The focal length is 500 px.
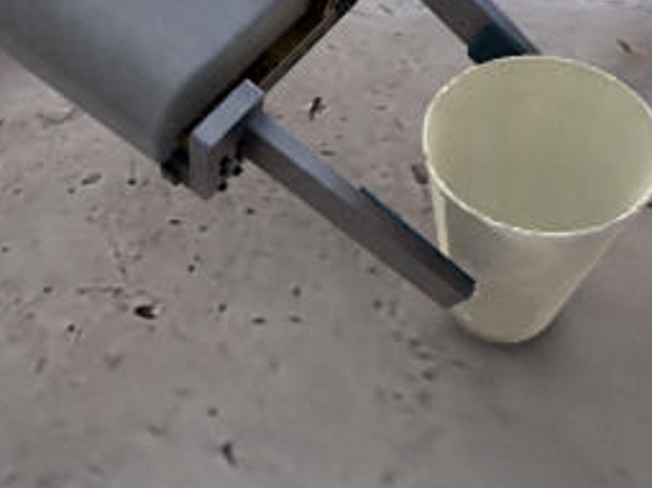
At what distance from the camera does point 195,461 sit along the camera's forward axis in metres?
0.24

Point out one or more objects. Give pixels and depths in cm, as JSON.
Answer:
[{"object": "cream plastic cup", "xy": [563, 200], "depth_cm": 22.7}]

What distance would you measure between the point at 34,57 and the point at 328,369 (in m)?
0.16

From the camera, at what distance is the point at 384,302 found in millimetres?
271

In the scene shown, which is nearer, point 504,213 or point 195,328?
point 504,213

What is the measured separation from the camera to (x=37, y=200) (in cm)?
35.5

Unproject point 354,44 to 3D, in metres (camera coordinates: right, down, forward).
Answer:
(0.028, -0.136, 0.399)

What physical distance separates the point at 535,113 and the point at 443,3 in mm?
60

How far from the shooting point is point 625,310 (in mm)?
241

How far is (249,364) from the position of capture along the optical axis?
0.866ft

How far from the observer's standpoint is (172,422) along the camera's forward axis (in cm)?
25.3

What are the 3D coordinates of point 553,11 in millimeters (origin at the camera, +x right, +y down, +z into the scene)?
(176, -170, 391)

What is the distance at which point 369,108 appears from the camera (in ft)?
1.18

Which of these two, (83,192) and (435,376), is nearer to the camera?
(435,376)

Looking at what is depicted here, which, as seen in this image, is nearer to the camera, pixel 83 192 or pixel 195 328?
pixel 195 328

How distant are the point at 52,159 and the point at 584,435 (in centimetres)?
35.6

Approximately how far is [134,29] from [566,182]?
171mm

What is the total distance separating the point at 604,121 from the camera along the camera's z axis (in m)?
0.19
